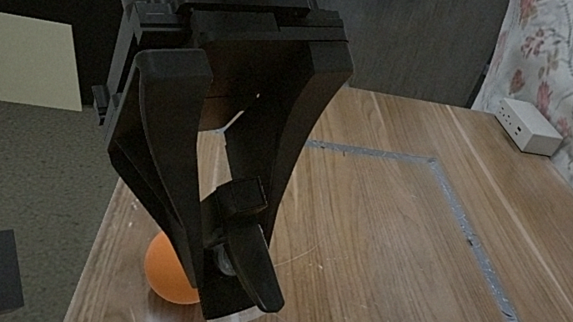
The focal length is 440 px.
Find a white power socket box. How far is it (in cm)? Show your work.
Location: (526, 139)
Endpoints: (502, 100), (551, 155)
Apparent size = √((551 − 502)² + (155 − 100)²) = 74 px
True size ≈ 15.0 cm
Depth = focal length × true size ÷ apparent size = 440 × 15.0 ÷ 74 = 89.2 cm
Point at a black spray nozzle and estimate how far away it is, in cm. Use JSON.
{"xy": [235, 282], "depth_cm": 21.5}
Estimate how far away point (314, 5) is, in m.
0.177
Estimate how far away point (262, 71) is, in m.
0.178
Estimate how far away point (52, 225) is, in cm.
150.8
